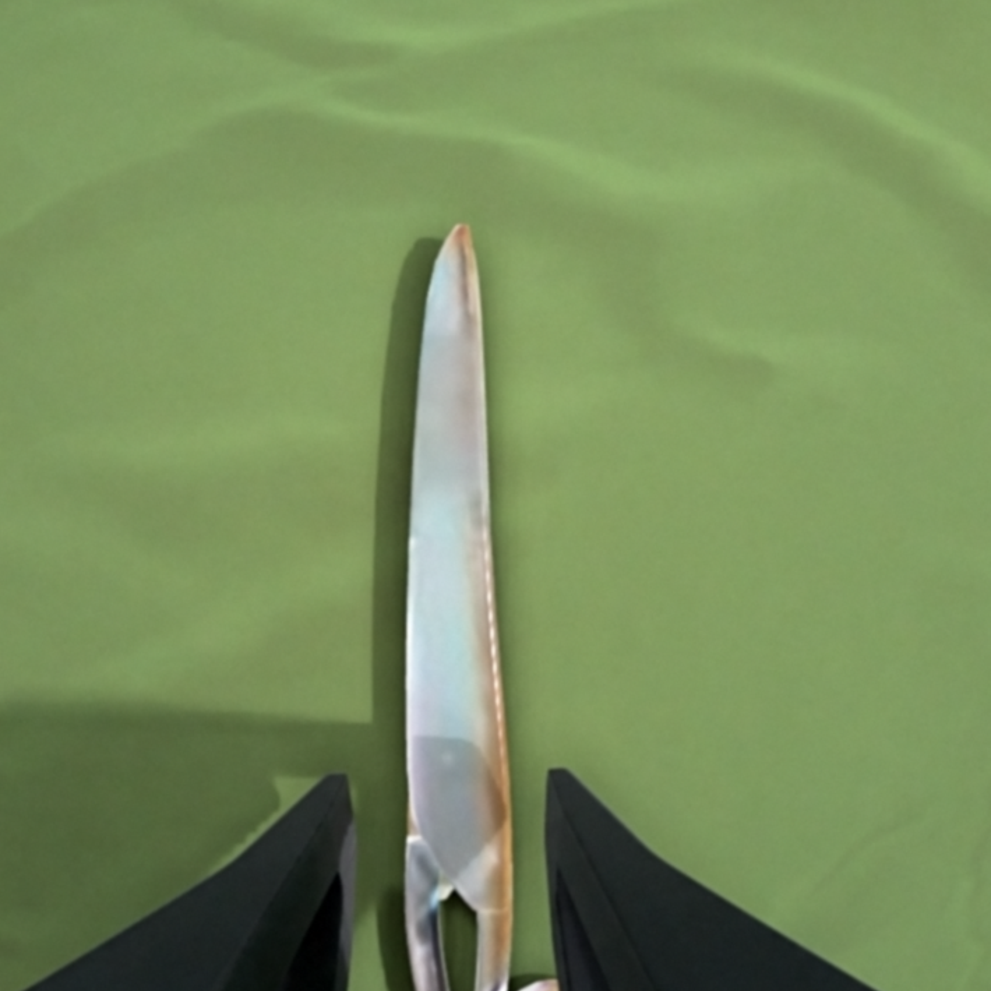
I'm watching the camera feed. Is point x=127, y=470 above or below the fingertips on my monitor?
above
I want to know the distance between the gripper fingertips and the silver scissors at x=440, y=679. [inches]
0.8 inches
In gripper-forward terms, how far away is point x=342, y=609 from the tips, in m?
0.027 metres
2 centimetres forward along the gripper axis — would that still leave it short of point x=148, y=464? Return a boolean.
true
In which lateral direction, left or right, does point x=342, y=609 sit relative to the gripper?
left
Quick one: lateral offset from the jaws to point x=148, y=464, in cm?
left: 5.1 centimetres
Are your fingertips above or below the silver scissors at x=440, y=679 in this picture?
below
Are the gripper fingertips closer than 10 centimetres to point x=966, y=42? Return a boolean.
false
